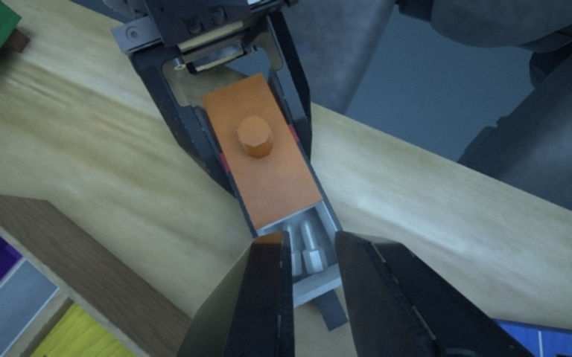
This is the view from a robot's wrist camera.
Give me the side offset to the point at 23,213, measured from the fingertips. Reply in plain English.
137 mm to the left, more or less.
How long is a straight line from the fingertips to the point at 542,42? Reply in plain English.
I'd put it at 249 mm.
find the forward offset of the point at 9,135 from the fingertips along the gripper's pointing direction
Reply in plain English.
78 mm along the approach axis.
Report the horizontal and vertical correction that brings the gripper in line with the point at 9,135. Reply in plain English.
184 mm to the left and 28 mm up.
The point at 23,213: how far in front of the fingers, along the direction the hand points? Reply in plain English.
Something like 32 mm.
